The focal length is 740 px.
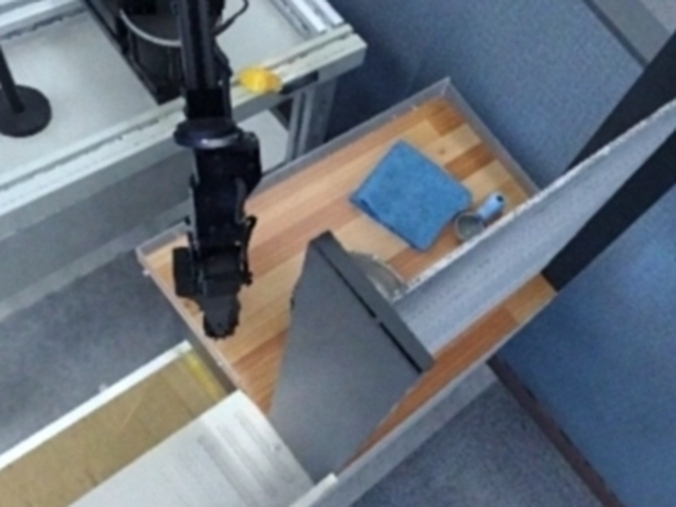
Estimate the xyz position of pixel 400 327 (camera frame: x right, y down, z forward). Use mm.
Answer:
(34, 35, 361)

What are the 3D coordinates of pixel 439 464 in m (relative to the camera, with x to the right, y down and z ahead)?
(0.193, 0.372, 1.312)

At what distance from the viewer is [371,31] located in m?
1.122

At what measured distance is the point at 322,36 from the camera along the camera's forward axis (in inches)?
37.55

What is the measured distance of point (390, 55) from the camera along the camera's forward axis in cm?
111.4

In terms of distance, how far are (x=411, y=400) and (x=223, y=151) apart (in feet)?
1.098

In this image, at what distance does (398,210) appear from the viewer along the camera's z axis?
2.809ft

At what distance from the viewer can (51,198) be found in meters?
0.842

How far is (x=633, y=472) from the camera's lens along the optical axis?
1.165 meters

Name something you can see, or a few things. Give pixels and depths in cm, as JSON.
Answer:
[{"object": "blue folded cloth", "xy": [424, 196], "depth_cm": 86.7}]

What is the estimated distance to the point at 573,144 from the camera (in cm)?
86.6

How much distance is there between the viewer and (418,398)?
2.554 ft

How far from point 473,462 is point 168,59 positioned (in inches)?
33.95

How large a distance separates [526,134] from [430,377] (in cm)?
35.6
